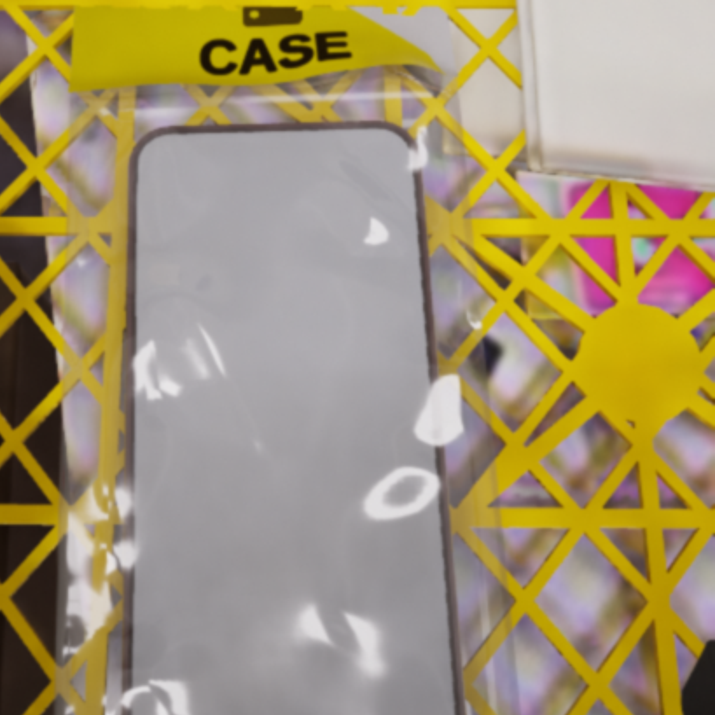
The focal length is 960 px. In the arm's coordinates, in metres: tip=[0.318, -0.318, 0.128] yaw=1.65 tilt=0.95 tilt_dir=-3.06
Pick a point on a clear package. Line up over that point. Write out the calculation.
Clear package: at (343, 357)
Going straight down, the gripper lands at: (304, 623)
Offset right in the image ~ 0.010 m
Offset up in the image ~ 0.058 m
Image right, in the arm's axes = (cos(yaw), sin(yaw)) = (cos(1.65), sin(1.65)) = (-0.079, 0.997)
Image up, in the arm's axes = (-sin(yaw), cos(yaw)) = (-0.997, -0.079)
Move = offset right * image right + offset up * image up = 0.010 * (-0.079, 0.997) + 0.058 * (-0.997, -0.079) = (-0.059, 0.005) m
New position = tip + move = (0.318, -0.318) + (-0.059, 0.005) = (0.259, -0.313) m
Distance to move = sqrt((-0.059)**2 + 0.005**2) = 0.059 m
Lined up before the move (within 0.02 m)? 0.059 >= 0.02, so no
